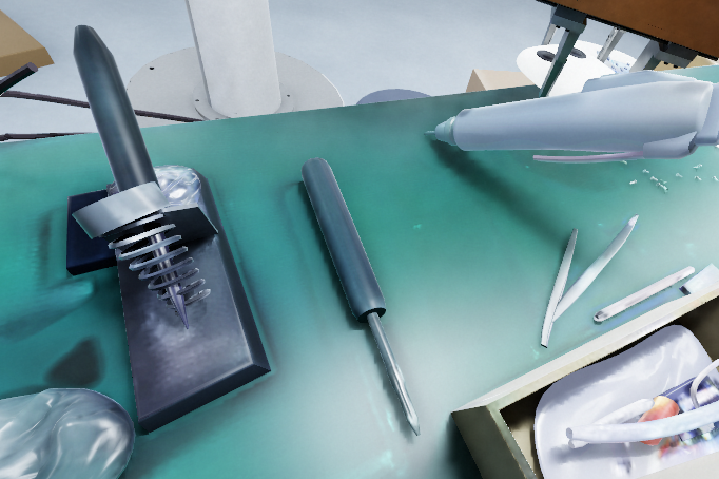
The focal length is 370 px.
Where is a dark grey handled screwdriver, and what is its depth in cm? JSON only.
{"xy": [356, 283], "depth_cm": 22.5}
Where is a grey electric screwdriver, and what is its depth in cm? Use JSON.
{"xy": [625, 114], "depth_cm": 21.1}
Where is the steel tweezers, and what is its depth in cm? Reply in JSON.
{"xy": [545, 333], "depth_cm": 25.5}
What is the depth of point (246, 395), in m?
0.20
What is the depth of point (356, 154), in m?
0.32
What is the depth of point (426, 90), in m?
1.80
